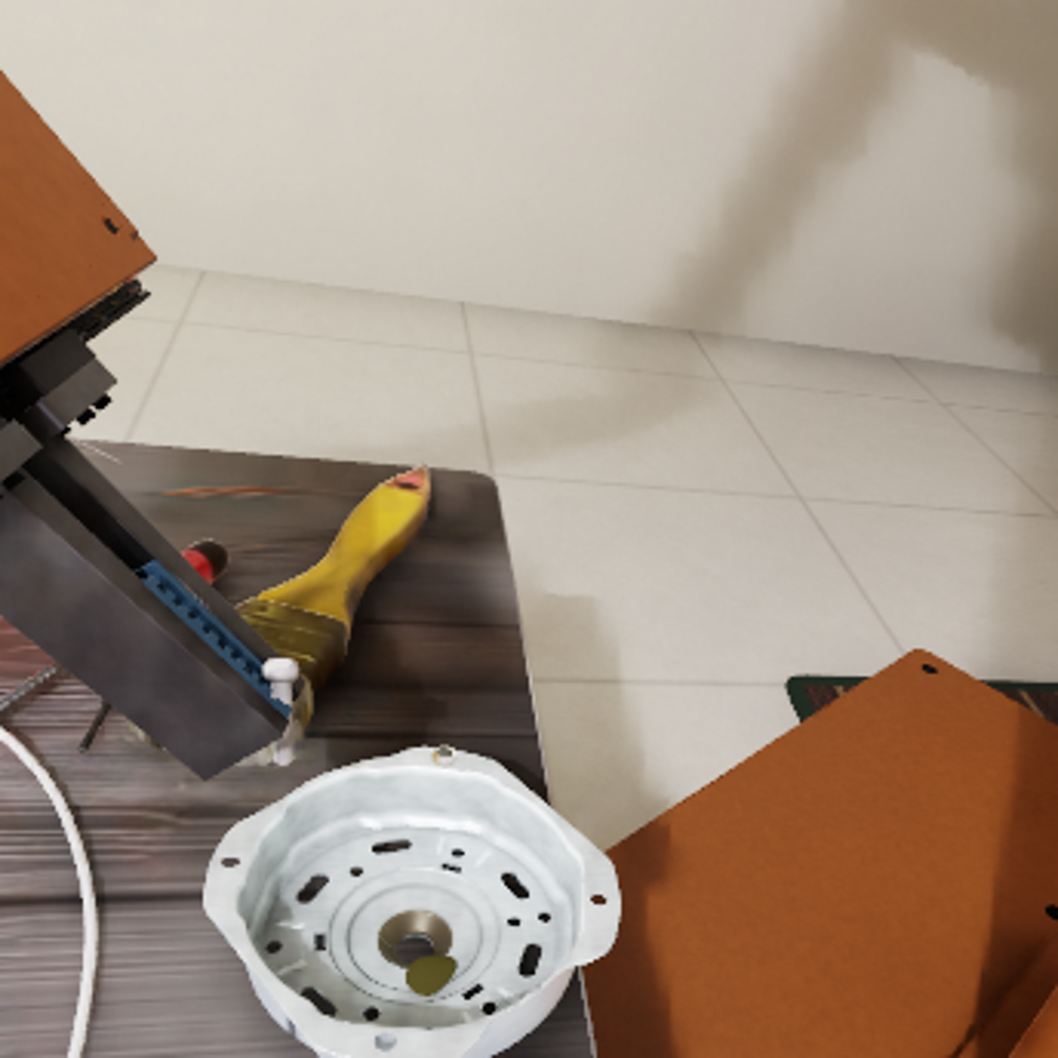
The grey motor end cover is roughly 3 in across.
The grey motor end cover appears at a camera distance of 10 in.
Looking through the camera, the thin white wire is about 9 in away.
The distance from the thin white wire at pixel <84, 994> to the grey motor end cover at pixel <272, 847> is 2 in.
